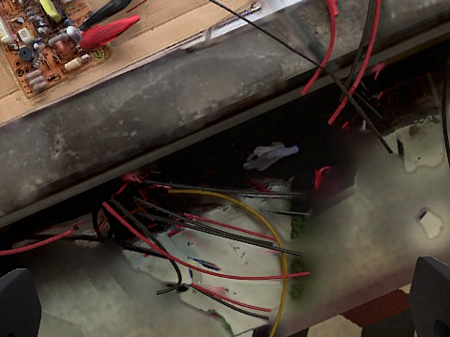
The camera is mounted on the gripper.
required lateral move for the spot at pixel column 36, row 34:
Left.
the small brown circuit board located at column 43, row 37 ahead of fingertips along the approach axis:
0.329 m.
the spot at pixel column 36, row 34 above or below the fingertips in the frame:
Above.
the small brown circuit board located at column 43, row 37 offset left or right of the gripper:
0.143 m left.
